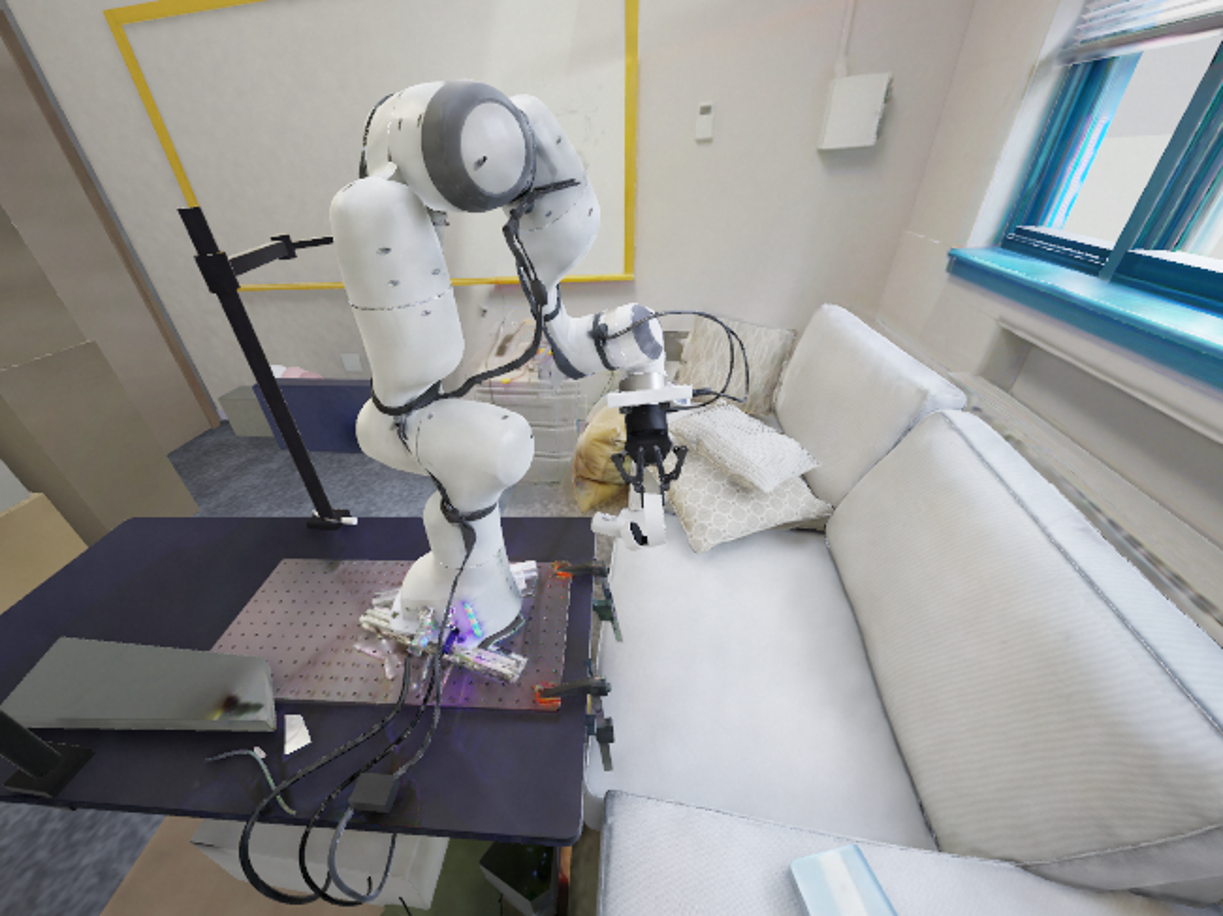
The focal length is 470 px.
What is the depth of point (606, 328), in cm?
74.3
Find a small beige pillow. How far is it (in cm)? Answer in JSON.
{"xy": [776, 463], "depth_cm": 132.5}
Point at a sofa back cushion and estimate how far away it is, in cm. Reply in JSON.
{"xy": [1033, 638], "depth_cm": 77.6}
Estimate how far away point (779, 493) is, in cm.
140.7
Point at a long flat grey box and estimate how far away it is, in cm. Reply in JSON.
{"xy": [138, 691], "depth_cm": 73.0}
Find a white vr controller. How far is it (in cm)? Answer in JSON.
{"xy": [655, 538], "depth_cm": 75.9}
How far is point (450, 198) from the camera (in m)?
0.439
